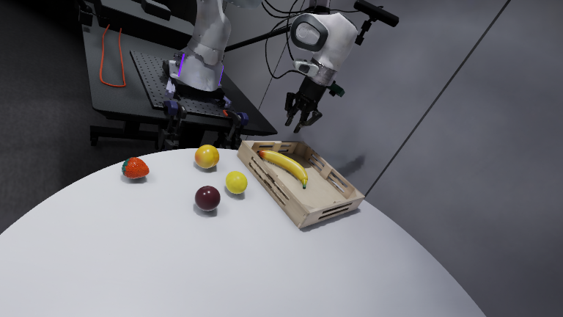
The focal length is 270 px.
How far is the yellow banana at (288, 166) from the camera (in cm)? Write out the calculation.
Physical size: about 15.5 cm
Edges: (266, 150), (307, 180)
Size in the image = sqrt((307 - 266)^2 + (180 - 150)^2) = 51 px
Depth = focal length * physical size / size in the image = 270 * 15.5 / 51 = 82.1 cm
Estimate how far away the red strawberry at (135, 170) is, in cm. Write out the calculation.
Physical size: about 4.3 cm
Edges: (135, 157), (135, 178)
Size in the image = 178 - 157 = 21 px
Depth = focal length * physical size / size in the image = 270 * 4.3 / 21 = 55.3 cm
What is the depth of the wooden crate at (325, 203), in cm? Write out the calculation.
Physical size: about 32.6 cm
Edges: (252, 140), (335, 215)
Size in the image = sqrt((335 - 252)^2 + (215 - 140)^2) = 112 px
Depth = focal length * physical size / size in the image = 270 * 32.6 / 112 = 78.6 cm
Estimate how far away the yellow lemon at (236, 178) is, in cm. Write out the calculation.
Physical size: about 5.3 cm
Edges: (236, 171), (236, 193)
Size in the image = 193 - 171 = 22 px
Depth = focal length * physical size / size in the image = 270 * 5.3 / 22 = 65.0 cm
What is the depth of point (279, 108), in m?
2.124
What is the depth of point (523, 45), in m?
1.027
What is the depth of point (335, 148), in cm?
169.3
